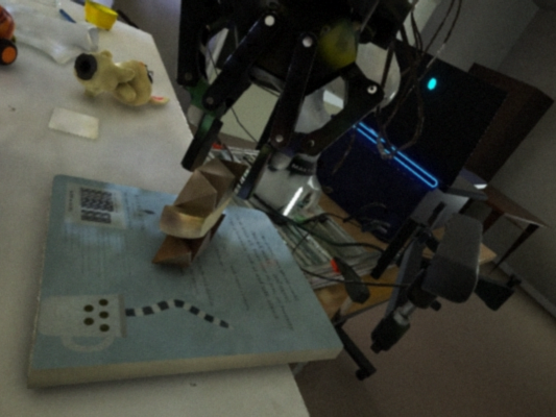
What is the depth value of the off-white rectangular slab located at column 61, row 119?
(A) 155.6 centimeters
(B) 75.1 centimeters
(C) 36.2 centimeters
(D) 322.6 centimeters
Answer: (C) 36.2 centimeters
Of the light blue board book located at column 120, row 312 and the yellow plush toy located at column 96, row 69, which is a longer way from the camera?
(A) the yellow plush toy
(B) the light blue board book
Answer: (A) the yellow plush toy
Is the brown block located at column 170, row 252 nearer than 10 centimeters to the camera or not?
(A) No
(B) Yes
Answer: (A) No
For this image, is the camera closer to the spot at column 266, row 226 or not, when compared with the wooden block located at column 212, row 177?
(A) No
(B) Yes
Answer: (A) No
The spot at column 43, row 121 or the tan faceted block located at column 195, row 228, which one's closer?
(A) the tan faceted block located at column 195, row 228
(B) the spot at column 43, row 121
Answer: (A) the tan faceted block located at column 195, row 228
